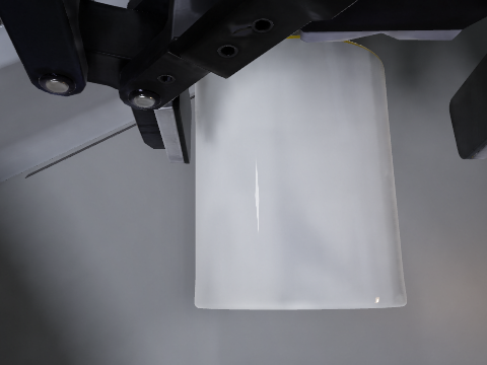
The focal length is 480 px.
**Question:** Determine whether the gripper is lined up with the point at <53, 298> to a tolerance of 50 millimetres.
**Answer:** no

**Question:** How far laterally do the gripper fingers have to travel to be aligned with the point at <14, 292>? (Unit: mm) Don't use digits.
**Answer:** one hundred seventeen millimetres left

**Question:** sideways and vertical correction to aim the gripper at the point at <472, 364>? (Unit: mm) Don't use digits.
**Answer:** one hundred three millimetres right and sixty-seven millimetres down

**Question:** Along the approach vector, what's the offset from the TCP to the point at <53, 298>? (Unit: mm) Don't use digits.
**Answer:** fifty millimetres

**Question:** In the gripper's frame, where vertically is the point at <14, 292> compared with the gripper's line of pointing? (Unit: mm) Don't use digits.
**Answer:** forty-one millimetres down

